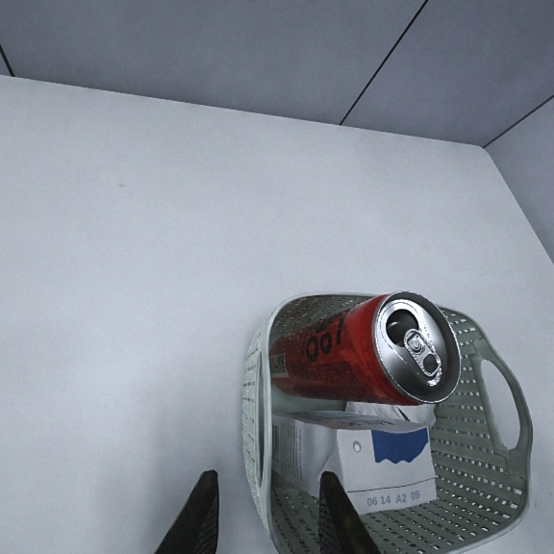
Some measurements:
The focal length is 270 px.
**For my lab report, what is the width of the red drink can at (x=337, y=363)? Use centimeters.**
about 5.5 centimeters

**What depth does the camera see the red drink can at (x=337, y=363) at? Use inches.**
about 5.8 inches

